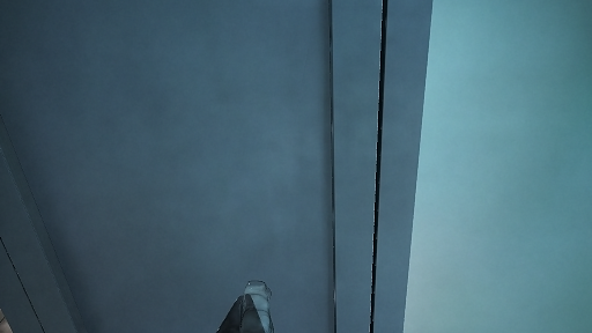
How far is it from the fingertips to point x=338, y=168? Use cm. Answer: Close to 14.7 cm.
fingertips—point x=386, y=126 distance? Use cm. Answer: Approximately 15.7 cm.
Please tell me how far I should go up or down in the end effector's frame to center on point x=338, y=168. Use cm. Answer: Shift 2.4 cm down.
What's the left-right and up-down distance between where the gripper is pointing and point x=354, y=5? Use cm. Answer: That's 5.3 cm right and 7.3 cm up.
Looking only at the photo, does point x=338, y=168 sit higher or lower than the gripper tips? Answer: In the photo, point x=338, y=168 appears higher than the gripper tips.
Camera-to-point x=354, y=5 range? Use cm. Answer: Depth: 20.3 cm.
